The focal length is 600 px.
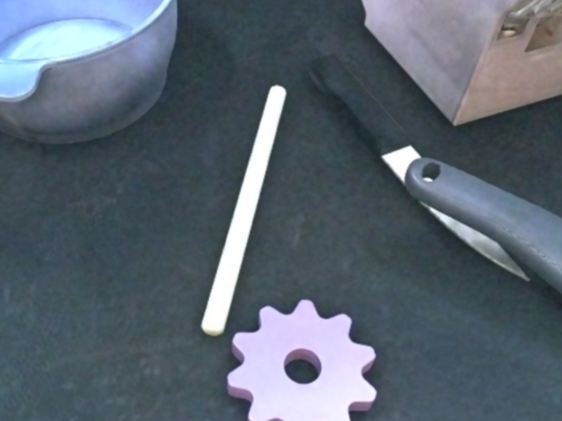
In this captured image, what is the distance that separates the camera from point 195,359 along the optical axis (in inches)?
8.70

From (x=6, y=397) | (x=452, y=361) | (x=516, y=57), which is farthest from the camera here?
(x=516, y=57)

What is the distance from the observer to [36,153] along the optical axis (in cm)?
28.0

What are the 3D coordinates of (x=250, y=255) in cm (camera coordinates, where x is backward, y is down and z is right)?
(-25.1, 1.9, -1.3)

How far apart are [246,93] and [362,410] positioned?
6.84 inches

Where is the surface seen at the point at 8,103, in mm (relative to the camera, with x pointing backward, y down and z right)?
(-254, -46, -117)

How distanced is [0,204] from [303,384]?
0.15 meters

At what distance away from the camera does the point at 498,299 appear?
247 millimetres

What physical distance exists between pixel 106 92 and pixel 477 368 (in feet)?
0.62

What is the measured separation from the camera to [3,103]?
25.5 centimetres

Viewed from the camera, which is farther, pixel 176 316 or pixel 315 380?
pixel 176 316

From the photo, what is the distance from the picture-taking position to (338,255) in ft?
0.83

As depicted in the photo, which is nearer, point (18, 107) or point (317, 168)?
point (18, 107)

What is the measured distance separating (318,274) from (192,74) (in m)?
0.14

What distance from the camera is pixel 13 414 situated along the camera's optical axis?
8.01 inches

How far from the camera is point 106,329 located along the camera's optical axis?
0.23 meters

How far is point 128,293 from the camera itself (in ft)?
0.78
